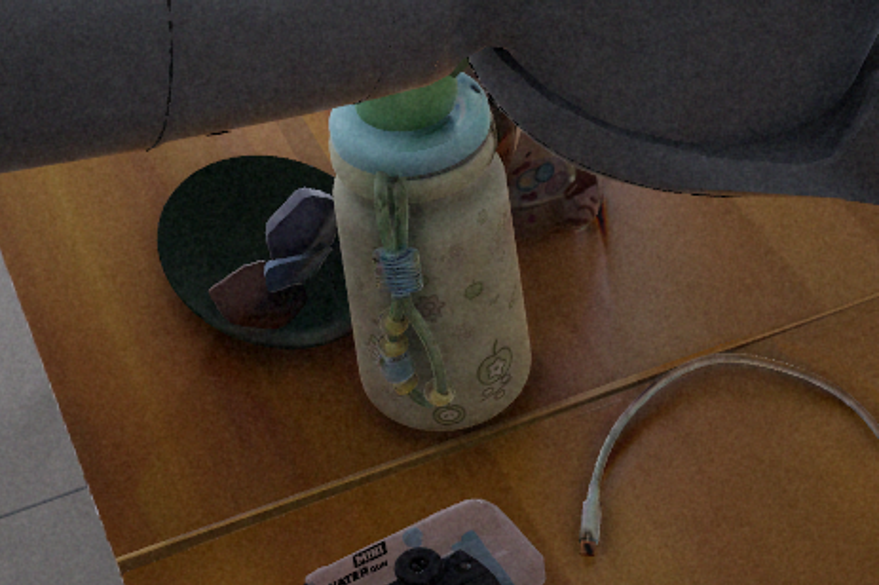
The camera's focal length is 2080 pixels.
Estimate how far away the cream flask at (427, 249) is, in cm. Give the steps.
Real span ≈ 7.7 cm
Edge pixels: (343, 262), (514, 236)
Apparent span = √((514 − 343)² + (262 − 236)²) = 173 px
Distance from the camera = focal length × real span ÷ apparent span = 2080 × 7.7 ÷ 173 = 92.6 cm
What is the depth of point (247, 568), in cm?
93.3
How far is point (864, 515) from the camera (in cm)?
91.2
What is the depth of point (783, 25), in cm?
45.3
